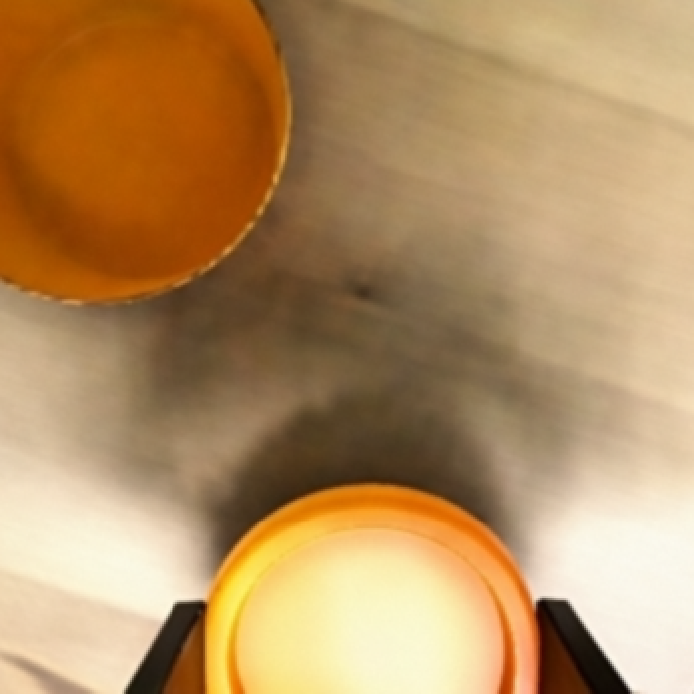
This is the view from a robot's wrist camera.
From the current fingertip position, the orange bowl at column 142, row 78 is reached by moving 5.5 cm left, 13.1 cm up and 0.8 cm forward.
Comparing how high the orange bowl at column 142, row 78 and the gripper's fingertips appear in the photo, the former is higher.
